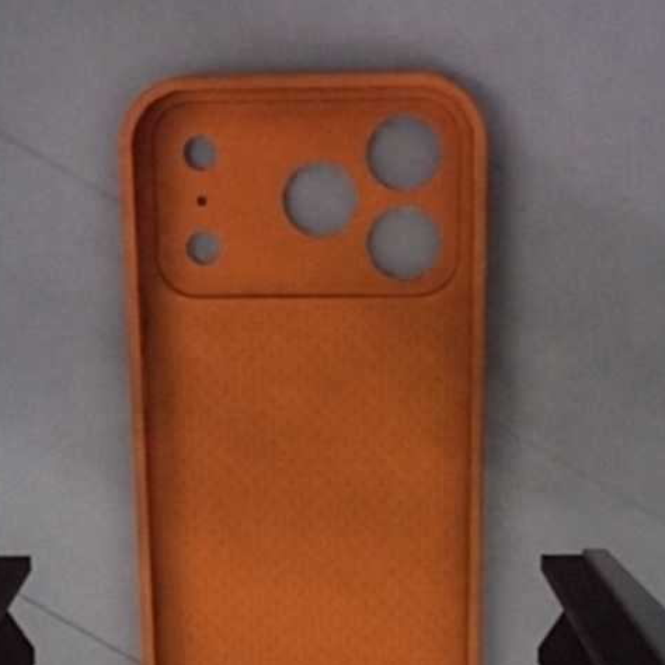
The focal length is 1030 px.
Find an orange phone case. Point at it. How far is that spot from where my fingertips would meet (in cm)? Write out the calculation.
Where the fingertips would meet: pixel (289, 572), depth ≈ 19.9 cm
Orange phone case: pixel (303, 437), depth ≈ 22.8 cm
Forward = object depth - fingertip depth = 22.8 - 19.9 = 2.9 cm
Right of the fingertips ≈ 0.2 cm
Down from the fingertips ≈ -2.3 cm
Straight-line distance = √(forward² + right² + down²) = √(2.9² + 0.2² + (-2.3)²) = 3.7 cm
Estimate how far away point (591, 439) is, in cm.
22.9
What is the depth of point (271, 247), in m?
0.224
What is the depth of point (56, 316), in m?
0.231
